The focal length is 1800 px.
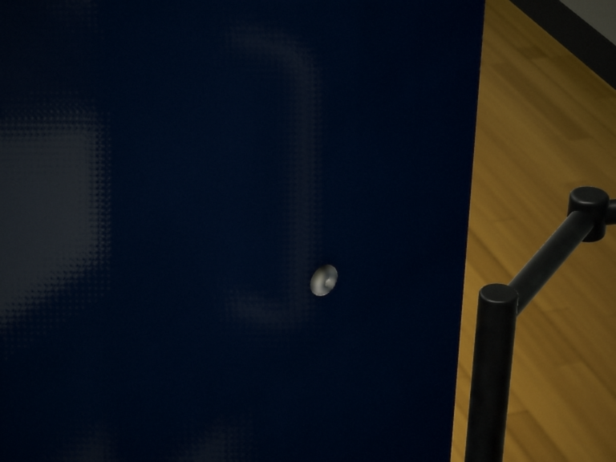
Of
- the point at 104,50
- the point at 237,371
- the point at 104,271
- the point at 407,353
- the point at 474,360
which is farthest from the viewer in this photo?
the point at 474,360

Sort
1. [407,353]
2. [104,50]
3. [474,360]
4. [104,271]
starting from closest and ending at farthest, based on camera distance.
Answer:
[104,50] < [104,271] < [407,353] < [474,360]

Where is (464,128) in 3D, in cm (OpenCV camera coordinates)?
(4.0, -2.6, 46.3)

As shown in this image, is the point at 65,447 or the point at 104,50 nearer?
the point at 104,50

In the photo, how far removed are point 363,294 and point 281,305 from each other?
28 mm

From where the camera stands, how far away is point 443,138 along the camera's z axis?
18.08 inches

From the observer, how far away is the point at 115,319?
0.411 m

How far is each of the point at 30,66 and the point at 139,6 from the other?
2.8 centimetres

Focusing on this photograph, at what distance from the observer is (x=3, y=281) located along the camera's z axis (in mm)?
386

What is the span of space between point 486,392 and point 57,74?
0.803 m

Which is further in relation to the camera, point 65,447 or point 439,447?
point 439,447

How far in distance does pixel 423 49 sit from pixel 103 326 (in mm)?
105

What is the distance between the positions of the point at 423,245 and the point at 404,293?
0.045 feet

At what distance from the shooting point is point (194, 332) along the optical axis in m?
0.429

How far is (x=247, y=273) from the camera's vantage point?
0.433 metres

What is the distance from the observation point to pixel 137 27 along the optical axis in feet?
1.253

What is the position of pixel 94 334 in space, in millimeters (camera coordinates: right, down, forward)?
(-49, 23, 408)

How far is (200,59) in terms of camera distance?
39.7 centimetres

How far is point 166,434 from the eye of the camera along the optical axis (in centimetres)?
43.6

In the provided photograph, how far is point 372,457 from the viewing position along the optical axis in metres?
0.492

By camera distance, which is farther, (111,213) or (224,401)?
(224,401)

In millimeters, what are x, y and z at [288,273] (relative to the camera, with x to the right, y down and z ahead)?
(-5, 10, 442)

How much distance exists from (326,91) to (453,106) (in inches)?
1.79
